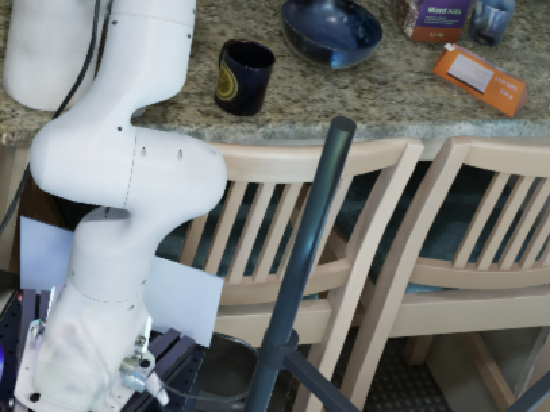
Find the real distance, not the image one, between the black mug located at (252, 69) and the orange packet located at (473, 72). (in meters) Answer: 0.49
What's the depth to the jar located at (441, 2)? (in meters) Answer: 2.79
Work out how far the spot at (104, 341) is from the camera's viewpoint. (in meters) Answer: 2.14
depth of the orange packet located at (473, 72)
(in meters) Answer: 2.75
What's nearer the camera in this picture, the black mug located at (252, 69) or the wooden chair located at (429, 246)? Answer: black mug
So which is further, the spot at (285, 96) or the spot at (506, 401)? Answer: spot at (506, 401)
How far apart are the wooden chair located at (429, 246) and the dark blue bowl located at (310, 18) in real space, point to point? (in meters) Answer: 0.50
